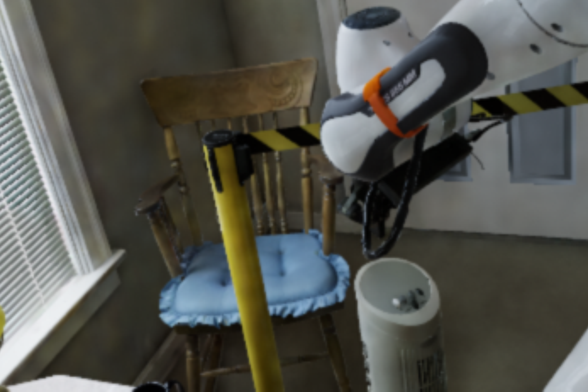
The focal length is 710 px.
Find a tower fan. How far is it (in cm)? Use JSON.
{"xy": [395, 362], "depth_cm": 128.4}
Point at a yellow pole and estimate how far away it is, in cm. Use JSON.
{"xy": [258, 330], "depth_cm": 149.0}
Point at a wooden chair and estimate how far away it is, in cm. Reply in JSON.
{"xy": [260, 90], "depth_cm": 210.7}
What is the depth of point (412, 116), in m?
0.65
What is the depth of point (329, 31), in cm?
246.8
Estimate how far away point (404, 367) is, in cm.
128.4
